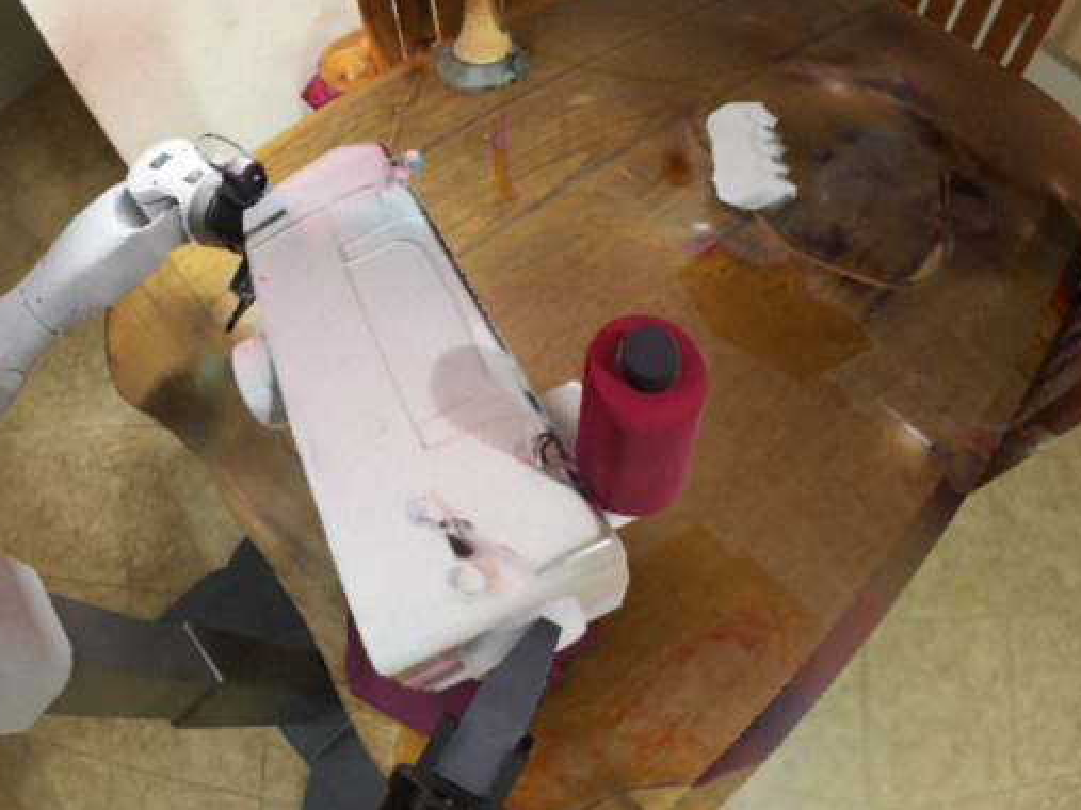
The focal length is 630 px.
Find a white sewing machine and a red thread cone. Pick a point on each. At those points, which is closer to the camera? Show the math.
White sewing machine: pixel (384, 310), depth ≈ 31.4 cm
Red thread cone: pixel (653, 371), depth ≈ 19.4 cm
Depths: 19.4 < 31.4
Closer to the camera: red thread cone
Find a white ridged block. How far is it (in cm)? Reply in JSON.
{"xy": [757, 171], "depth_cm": 70.5}
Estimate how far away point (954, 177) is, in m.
0.75
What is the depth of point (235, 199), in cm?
45.3
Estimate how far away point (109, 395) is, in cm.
162.5
